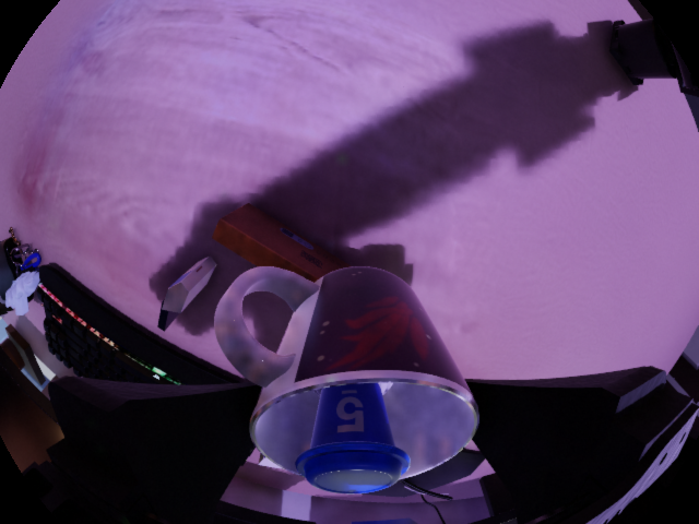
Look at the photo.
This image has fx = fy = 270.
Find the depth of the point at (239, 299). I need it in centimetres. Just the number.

7.6

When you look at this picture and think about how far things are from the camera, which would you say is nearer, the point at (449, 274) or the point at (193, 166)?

point at (193, 166)

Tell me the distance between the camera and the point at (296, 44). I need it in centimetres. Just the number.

13.7

